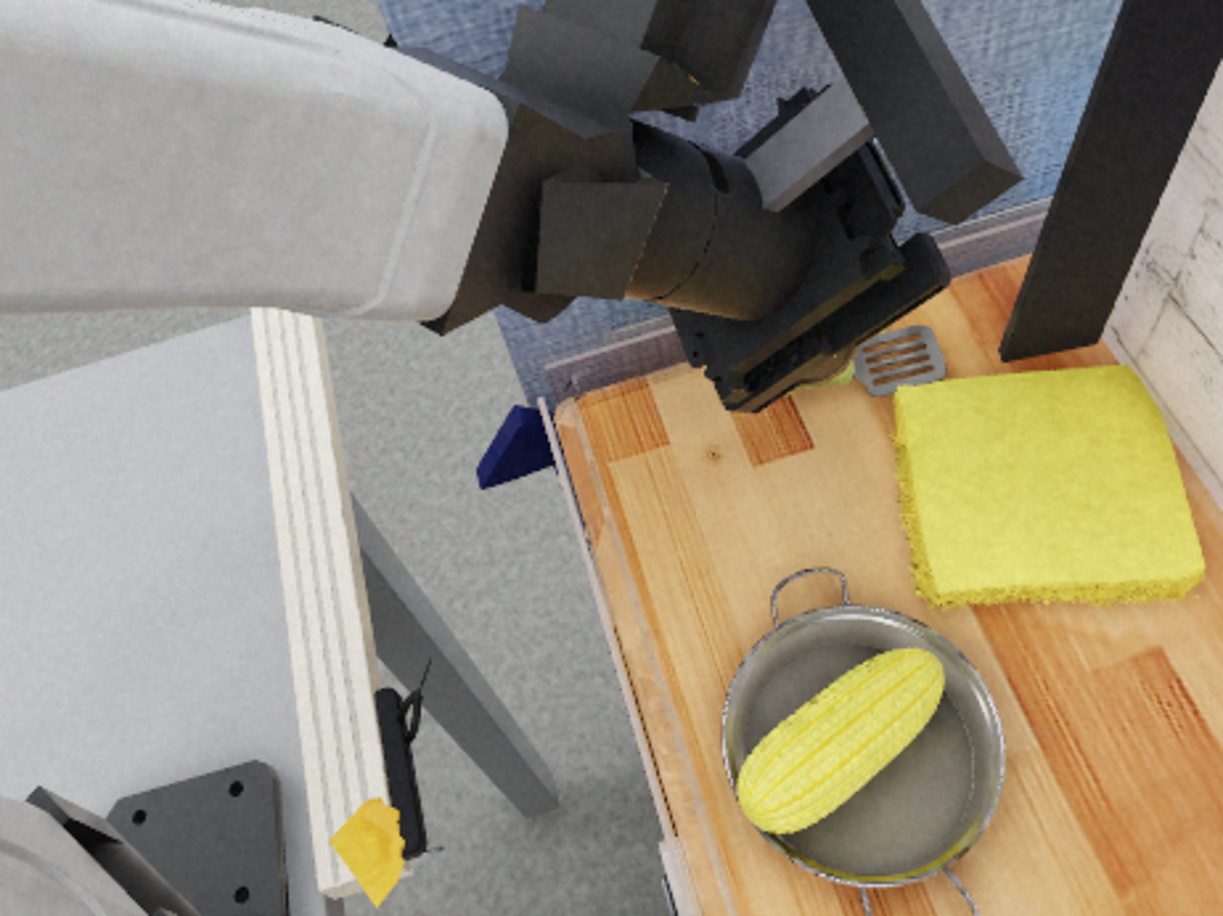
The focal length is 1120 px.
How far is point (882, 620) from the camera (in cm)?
44.0
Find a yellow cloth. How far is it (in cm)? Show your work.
Pixel: (1115, 493)
Endpoints: (900, 503), (1180, 480)
Span in the image = √((1180 - 900)² + (503 - 480)²) = 281 px
Real span ≈ 11.4 cm
Distance from the camera = focal length · real span / span in the image = 1120 · 11.4 / 281 = 45.4 cm
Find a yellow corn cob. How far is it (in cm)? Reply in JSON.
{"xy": [790, 769], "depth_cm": 38.9}
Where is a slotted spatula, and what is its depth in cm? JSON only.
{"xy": [933, 348], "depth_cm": 51.9}
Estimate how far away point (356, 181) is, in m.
0.225
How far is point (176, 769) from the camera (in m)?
0.472
